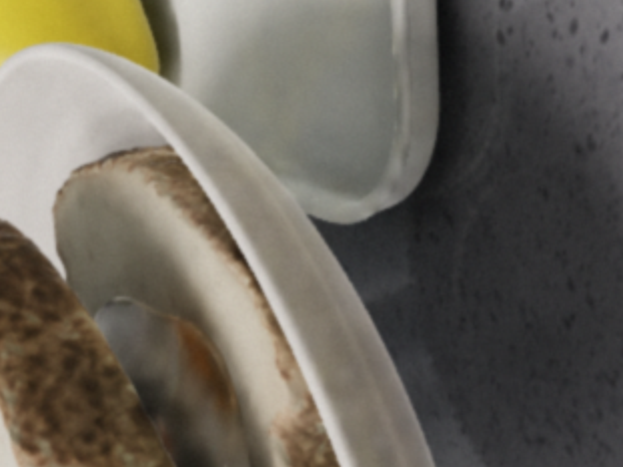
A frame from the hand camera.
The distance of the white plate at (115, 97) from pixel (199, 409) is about 6.3 centimetres.
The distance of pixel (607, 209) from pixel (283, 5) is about 10.7 centimetres.
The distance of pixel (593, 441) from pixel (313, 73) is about 11.1 centimetres.
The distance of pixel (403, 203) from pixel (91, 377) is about 9.9 centimetres.
